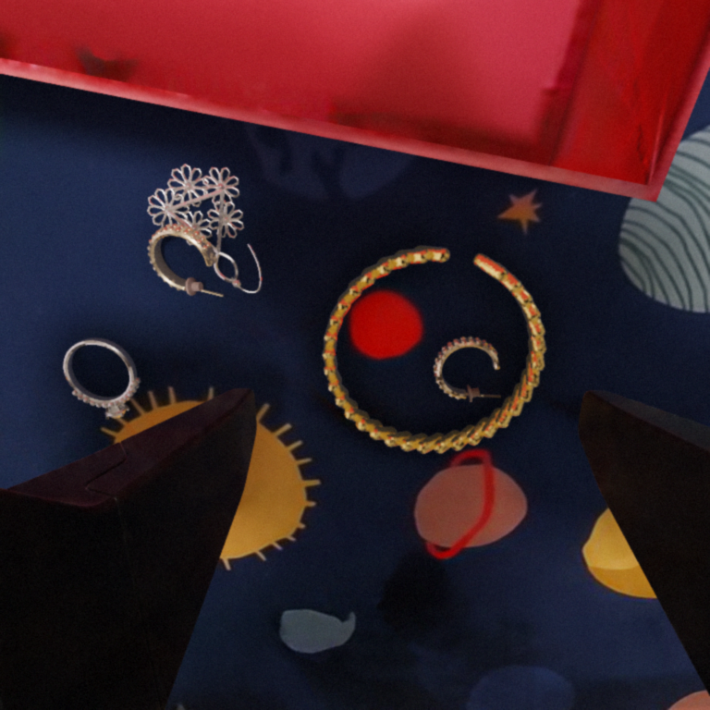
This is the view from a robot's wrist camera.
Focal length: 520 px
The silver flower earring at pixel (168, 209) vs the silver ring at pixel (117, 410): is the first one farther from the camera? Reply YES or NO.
NO
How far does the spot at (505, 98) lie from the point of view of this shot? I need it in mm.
116 mm
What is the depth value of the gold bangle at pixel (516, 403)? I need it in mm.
141 mm
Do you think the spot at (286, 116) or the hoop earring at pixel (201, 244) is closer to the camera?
The spot at (286, 116)
